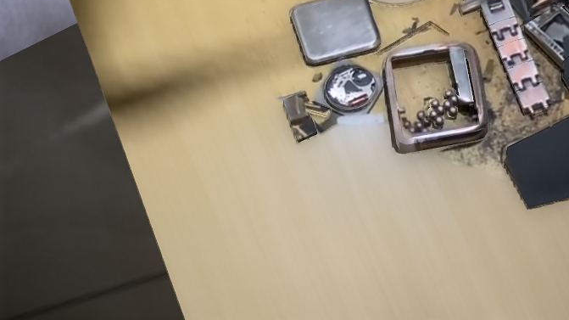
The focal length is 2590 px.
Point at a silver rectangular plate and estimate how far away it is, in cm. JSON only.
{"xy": [316, 30], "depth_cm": 111.5}
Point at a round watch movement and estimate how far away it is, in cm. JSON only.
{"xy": [355, 88], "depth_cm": 110.0}
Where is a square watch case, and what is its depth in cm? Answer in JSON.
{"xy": [413, 58], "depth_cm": 110.2}
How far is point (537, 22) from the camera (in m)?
1.109
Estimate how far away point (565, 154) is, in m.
1.080
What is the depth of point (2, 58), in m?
1.304
